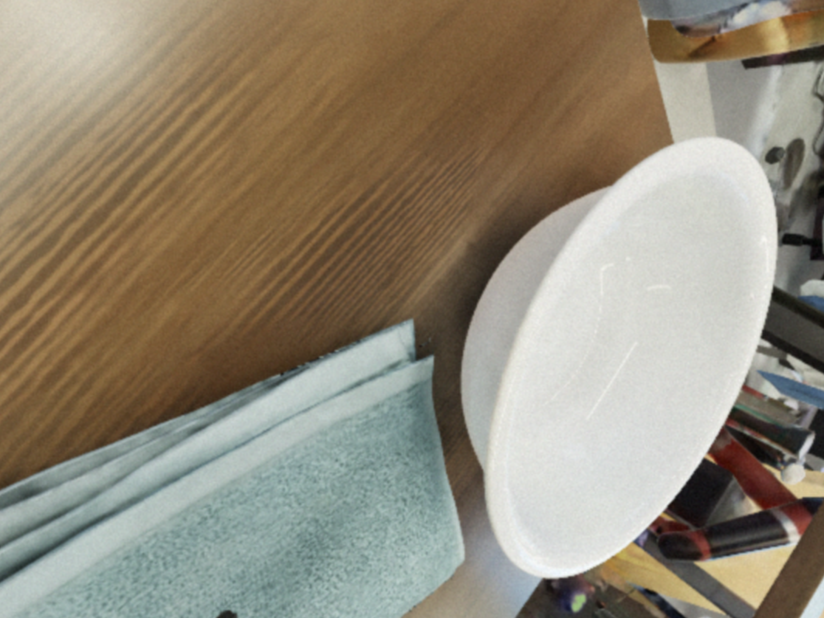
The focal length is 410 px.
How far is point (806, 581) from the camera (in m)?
0.23
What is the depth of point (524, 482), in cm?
22.6
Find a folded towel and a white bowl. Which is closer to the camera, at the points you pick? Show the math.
Folded towel: pixel (295, 505), depth ≈ 16.8 cm
White bowl: pixel (600, 299), depth ≈ 26.2 cm
Compare the depths: 16.8 < 26.2
Closer to the camera: folded towel
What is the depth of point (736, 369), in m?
0.24
